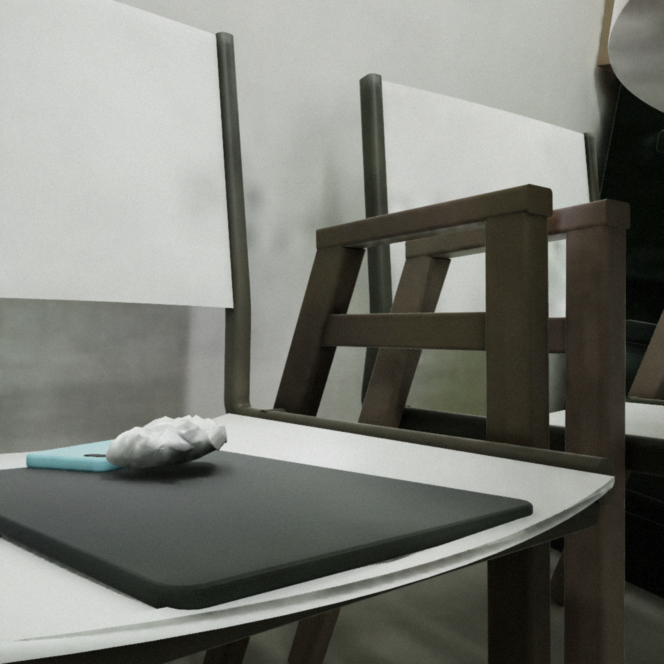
> Is it the case that point [332, 35] is closer to the camera than point [79, 319]?
No
> Is it the case that the laptop sleeve seen at [249, 509] is closer to the camera than the phone seen at [78, 462]?
Yes
> Is it the case that point [26, 580] is closer to the camera than the crumpled paper towel seen at [166, 437]?
Yes
> Is it the case that point [572, 54] is closer to the camera than point [67, 59]?
No
> How far does point [391, 359] lie from the point of view of this shot? No need to be exact. Tell me briefly.
Approximately 82 cm.
